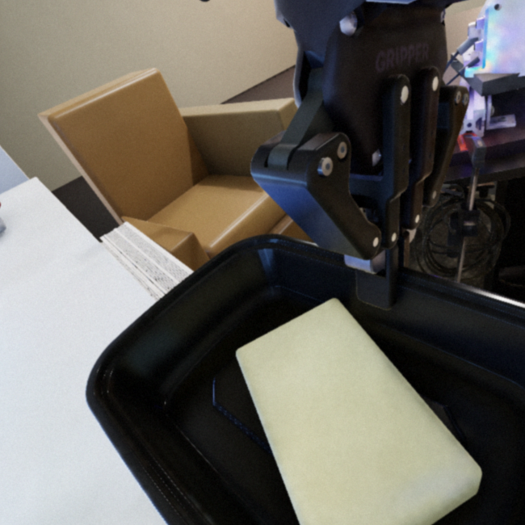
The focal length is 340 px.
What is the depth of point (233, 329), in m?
0.241
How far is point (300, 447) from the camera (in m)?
0.144
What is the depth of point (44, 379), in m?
0.348
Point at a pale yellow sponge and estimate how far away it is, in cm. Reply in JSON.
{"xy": [393, 468], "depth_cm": 12.9}
